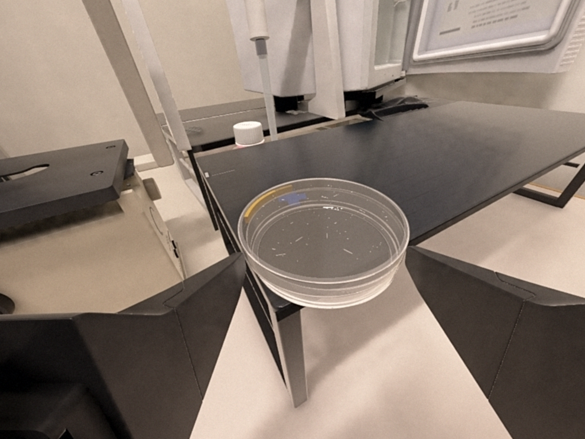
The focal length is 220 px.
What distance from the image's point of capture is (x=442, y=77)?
20.92 inches

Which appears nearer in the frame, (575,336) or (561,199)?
(575,336)

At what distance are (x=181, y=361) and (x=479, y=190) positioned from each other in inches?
8.76

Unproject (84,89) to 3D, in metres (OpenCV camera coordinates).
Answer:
(-0.555, -0.348, 0.584)

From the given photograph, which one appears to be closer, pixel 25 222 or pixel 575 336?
pixel 575 336

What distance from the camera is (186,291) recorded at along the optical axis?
0.068m

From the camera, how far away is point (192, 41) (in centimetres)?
65.2

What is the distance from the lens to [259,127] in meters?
0.302

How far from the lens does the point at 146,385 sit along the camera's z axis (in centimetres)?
4.9

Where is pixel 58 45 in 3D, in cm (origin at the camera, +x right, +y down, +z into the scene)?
(-56.3, -41.9, 52.8)

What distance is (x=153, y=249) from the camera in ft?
0.779

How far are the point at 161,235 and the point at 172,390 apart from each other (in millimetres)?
238

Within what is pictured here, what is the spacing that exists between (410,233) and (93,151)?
0.354 m

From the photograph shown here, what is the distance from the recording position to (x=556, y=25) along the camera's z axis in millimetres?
303

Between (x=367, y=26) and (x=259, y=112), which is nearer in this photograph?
(x=367, y=26)

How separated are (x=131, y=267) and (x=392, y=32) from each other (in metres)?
0.741

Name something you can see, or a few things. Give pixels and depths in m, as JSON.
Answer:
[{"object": "petri dish lid", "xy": [291, 249], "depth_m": 0.102}, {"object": "black plastic sheet", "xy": [379, 113], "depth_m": 0.384}, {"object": "white pipette", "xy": [256, 3], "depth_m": 0.263}]

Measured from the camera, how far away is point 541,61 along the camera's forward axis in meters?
0.329
